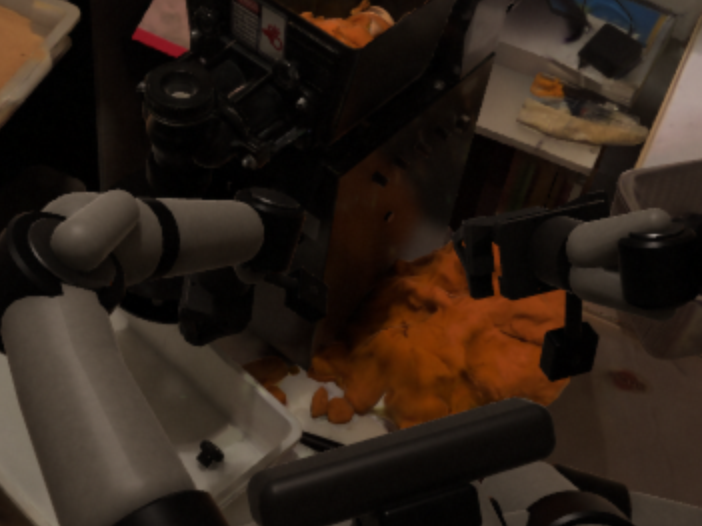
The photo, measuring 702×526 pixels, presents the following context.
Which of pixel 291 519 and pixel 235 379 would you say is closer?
pixel 291 519

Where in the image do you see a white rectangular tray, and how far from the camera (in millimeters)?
(11,5), 1901 millimeters

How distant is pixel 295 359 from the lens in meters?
1.612

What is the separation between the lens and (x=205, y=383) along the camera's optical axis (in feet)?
5.094

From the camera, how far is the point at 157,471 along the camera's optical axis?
0.678m

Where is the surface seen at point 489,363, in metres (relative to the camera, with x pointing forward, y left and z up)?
(1.549, -0.177, -0.128)

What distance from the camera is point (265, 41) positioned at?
127.3cm

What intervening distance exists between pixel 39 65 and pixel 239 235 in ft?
3.117

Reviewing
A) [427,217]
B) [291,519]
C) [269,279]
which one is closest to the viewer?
[291,519]

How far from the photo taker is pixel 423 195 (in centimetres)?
157.3

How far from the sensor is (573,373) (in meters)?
1.006

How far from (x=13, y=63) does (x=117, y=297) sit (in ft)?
3.801

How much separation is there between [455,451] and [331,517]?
0.257ft

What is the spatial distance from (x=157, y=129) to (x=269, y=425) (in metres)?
0.438

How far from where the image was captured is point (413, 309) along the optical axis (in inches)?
61.48

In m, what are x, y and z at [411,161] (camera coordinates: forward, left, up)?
(1.466, -0.073, 0.124)

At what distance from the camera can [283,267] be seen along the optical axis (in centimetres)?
103.8

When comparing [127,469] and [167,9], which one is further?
[167,9]
